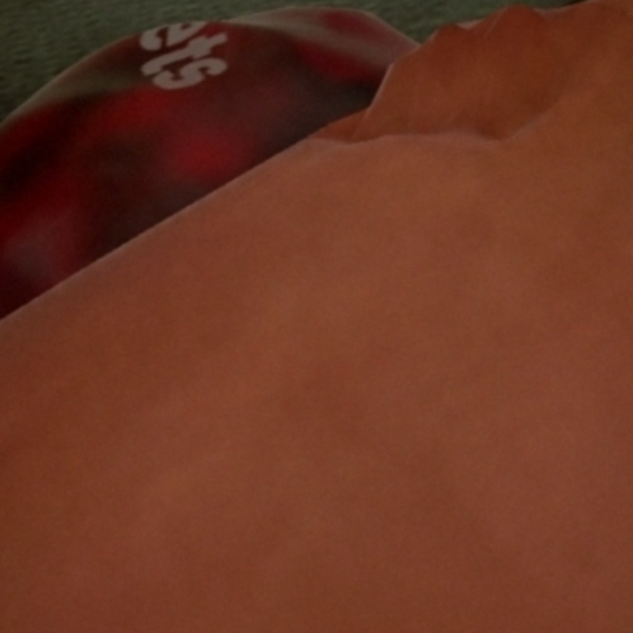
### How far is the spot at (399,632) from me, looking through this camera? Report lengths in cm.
Roughly 10.9 cm.

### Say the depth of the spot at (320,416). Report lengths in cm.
About 12.4 cm from the camera.

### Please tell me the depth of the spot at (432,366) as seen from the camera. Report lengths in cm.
Roughly 12.6 cm from the viewpoint.

